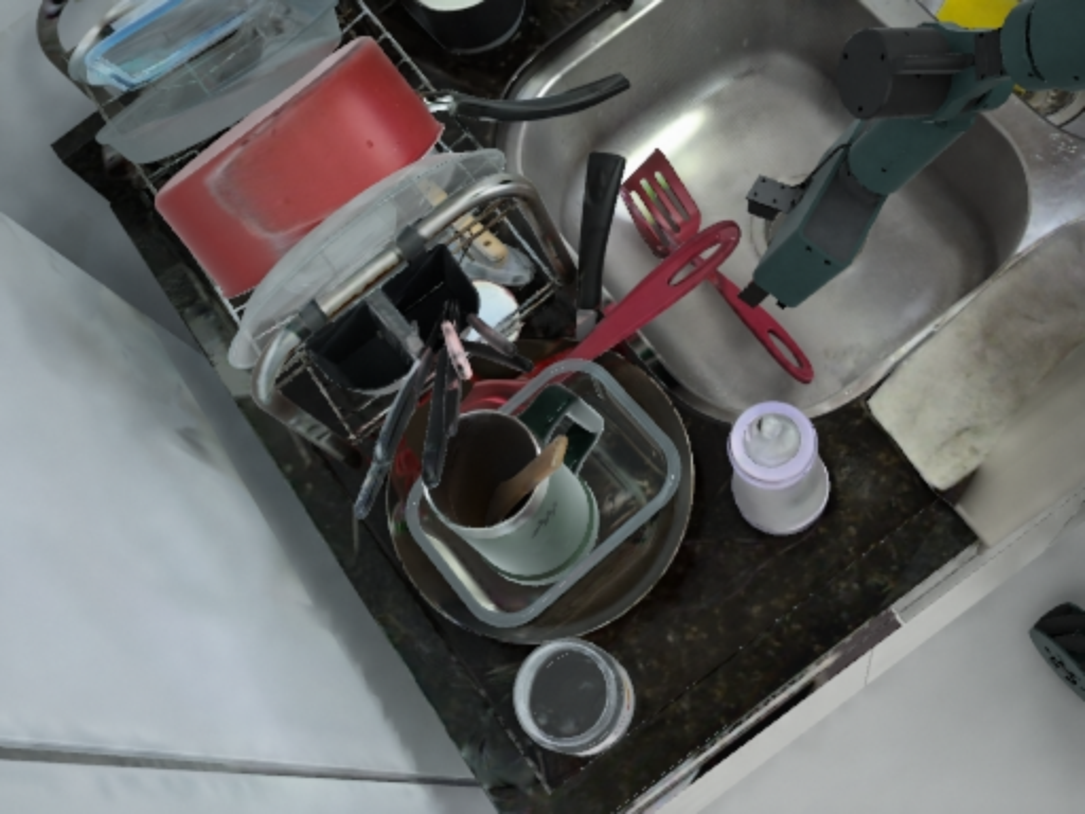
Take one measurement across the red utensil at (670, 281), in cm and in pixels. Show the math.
Actual size: about 16.1 cm
Edges: (581, 358), (737, 224)
Size in pixels = sqrt((737 - 581)^2 + (358 - 224)^2) = 206 px
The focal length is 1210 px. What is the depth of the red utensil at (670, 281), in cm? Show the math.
Distance from the camera = focal length * actual size / size in pixels = 1210 * 16.1 / 206 = 94.6 cm
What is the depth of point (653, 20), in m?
1.162
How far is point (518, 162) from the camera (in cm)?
112.6
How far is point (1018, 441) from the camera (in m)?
0.902
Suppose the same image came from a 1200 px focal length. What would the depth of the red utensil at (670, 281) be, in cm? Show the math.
Distance from the camera = focal length * actual size / size in pixels = 1200 * 16.1 / 206 = 93.8 cm
